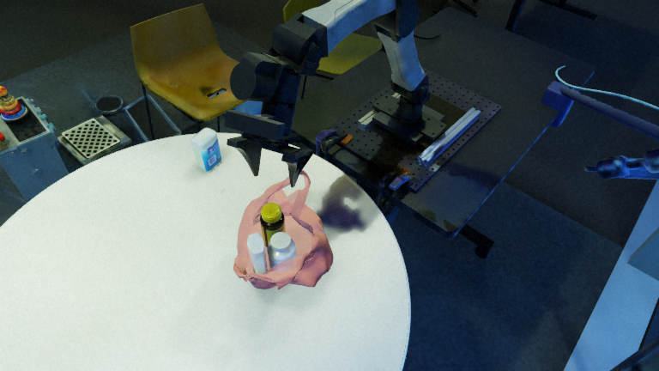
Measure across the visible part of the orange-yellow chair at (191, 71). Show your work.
Physical span ~ 43.6 cm
Edges: (141, 84), (237, 61)
Span in the image = sqrt((237 - 141)**2 + (84 - 61)**2) = 99 px
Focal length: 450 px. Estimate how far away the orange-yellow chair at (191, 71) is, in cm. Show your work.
Distance from the camera = focal length * physical span / span in the image = 450 * 43.6 / 99 = 198.2 cm
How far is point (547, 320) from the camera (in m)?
2.056
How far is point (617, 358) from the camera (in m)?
1.943
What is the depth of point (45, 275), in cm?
91.8
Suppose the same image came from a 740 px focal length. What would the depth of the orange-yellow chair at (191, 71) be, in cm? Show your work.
Distance from the camera = focal length * physical span / span in the image = 740 * 43.6 / 99 = 325.9 cm
